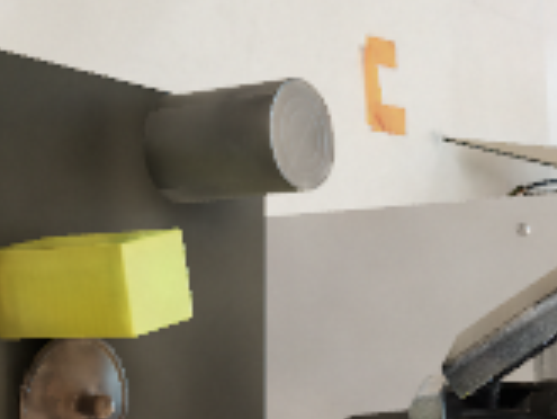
In terms of distance to the camera, which is greater: pixel (440, 5) or the yellow block located at (143, 295)?
The more distant is pixel (440, 5).
Depth to the brown round lid located at (72, 403), please. Use inches.
18.4 inches from the camera.
Depth estimate for the grey cylinder located at (214, 126), please. Use inches.
The grey cylinder located at (214, 126) sits about 19.7 inches away.
